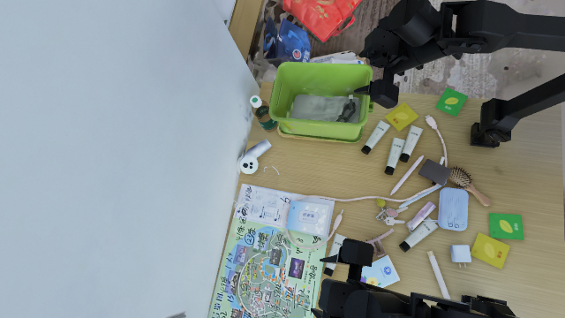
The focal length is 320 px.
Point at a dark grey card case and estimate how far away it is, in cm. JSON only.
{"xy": [440, 172], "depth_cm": 87.1}
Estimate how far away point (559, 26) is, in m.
0.479
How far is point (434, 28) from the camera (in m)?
0.523
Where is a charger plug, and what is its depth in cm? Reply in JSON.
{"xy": [455, 251], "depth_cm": 80.5}
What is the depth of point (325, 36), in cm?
193.5
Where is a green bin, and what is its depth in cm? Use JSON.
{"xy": [316, 85], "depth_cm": 97.0}
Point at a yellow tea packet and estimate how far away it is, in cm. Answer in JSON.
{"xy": [395, 117], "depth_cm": 95.9}
